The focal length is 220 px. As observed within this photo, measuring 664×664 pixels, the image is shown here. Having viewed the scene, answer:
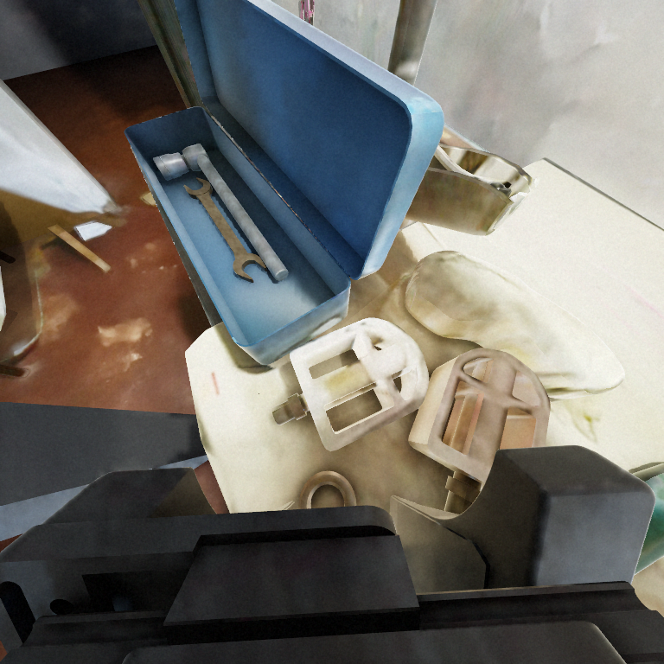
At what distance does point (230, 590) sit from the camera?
0.03m

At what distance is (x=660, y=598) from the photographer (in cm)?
12.4

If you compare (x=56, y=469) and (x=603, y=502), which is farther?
(x=56, y=469)

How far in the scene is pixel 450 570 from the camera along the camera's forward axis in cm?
6.7

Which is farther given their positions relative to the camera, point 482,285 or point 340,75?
point 482,285

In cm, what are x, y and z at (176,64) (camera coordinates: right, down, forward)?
(-46.9, -80.9, 66.6)

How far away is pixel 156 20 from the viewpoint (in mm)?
592

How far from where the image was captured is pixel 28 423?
0.32 m

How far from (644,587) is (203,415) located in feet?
0.94

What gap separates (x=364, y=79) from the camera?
86 mm

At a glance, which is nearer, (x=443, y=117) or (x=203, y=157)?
(x=443, y=117)

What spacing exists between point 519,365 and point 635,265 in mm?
207

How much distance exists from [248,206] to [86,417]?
1.616 feet

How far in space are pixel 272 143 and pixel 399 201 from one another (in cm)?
16.6

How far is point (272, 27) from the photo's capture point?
0.14 m

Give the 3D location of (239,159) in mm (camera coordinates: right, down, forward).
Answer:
(-95, -179, 228)

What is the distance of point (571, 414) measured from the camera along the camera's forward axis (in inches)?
6.34
